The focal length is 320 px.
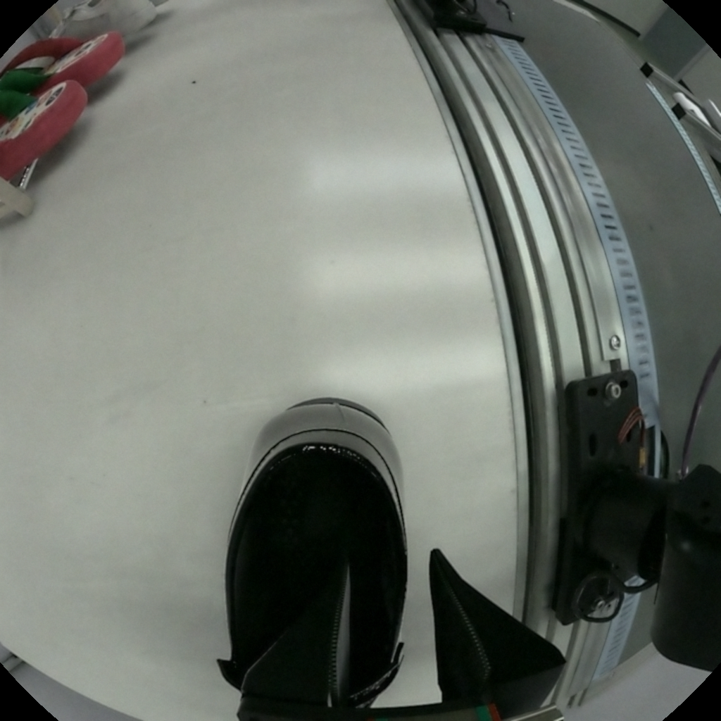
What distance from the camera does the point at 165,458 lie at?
0.177m

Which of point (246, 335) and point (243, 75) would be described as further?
point (243, 75)

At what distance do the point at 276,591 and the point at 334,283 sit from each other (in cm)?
19.0

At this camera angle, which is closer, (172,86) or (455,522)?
(455,522)

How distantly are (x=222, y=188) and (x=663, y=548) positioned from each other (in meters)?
0.363

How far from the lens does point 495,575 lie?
179mm

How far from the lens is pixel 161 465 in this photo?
176 millimetres

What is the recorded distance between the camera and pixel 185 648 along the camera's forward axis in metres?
0.159

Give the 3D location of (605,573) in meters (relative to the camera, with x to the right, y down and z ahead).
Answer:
(0.159, 0.139, 0.135)

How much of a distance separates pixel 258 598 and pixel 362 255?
21.2 cm

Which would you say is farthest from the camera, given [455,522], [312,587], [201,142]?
[201,142]

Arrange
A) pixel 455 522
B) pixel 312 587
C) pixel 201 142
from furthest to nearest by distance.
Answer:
pixel 201 142, pixel 455 522, pixel 312 587

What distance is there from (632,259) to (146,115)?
1.570 feet

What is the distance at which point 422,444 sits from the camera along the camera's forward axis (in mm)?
187

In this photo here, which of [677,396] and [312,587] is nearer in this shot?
[312,587]

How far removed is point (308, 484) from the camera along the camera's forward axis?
0.495 ft

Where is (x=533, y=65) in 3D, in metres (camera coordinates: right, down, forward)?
(0.207, -0.353, 0.232)

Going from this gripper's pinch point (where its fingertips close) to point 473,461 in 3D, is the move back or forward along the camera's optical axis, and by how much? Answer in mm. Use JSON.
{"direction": "forward", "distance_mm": 63}

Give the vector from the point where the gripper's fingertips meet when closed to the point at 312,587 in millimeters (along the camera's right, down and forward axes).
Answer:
(-41, 35, 31)

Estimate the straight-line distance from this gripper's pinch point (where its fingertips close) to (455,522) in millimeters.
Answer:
76

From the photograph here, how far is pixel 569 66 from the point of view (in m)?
0.241

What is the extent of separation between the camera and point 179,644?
15.9 centimetres

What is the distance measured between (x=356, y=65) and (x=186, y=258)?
24.3 cm

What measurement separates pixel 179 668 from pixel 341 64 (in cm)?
56.9

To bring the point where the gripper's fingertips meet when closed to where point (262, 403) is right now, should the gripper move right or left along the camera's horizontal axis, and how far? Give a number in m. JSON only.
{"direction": "left", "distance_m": 0.071}

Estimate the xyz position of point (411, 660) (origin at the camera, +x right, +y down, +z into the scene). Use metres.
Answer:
(0.039, 0.226, 0.168)

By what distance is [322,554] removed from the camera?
15.3 cm
